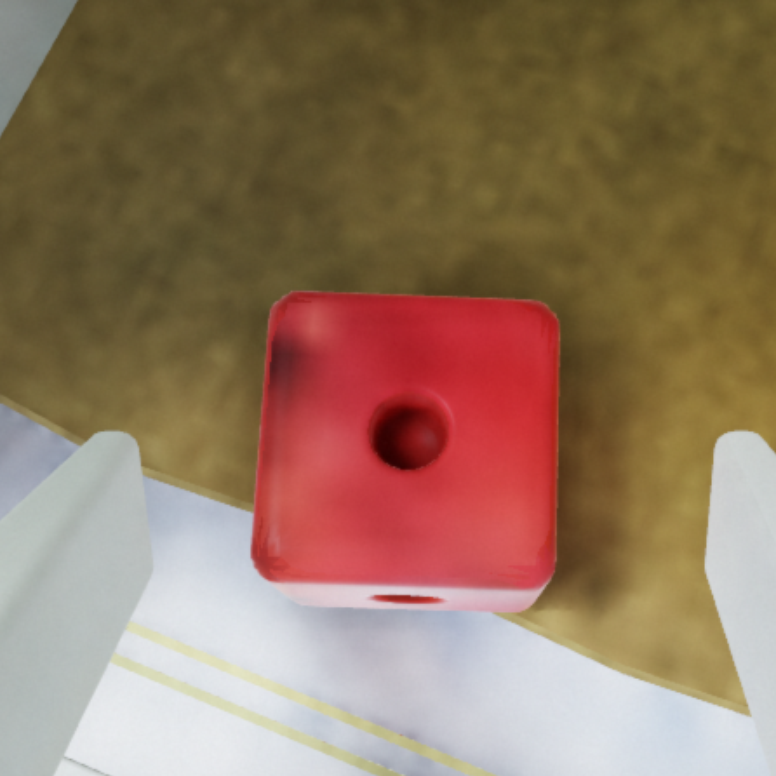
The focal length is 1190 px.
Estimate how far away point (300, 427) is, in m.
0.137
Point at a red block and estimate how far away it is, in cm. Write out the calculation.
Location: (418, 399)
Edge pixels: (259, 446), (558, 458)
Apparent size = sqrt((558 - 259)**2 + (458 - 446)**2) = 299 px
Physical size ~ 3.4 cm
Distance from the camera = focal length * physical size / apparent size = 1190 * 3.4 / 299 = 13.5 cm
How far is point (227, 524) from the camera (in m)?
0.171
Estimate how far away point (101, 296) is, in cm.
17.8
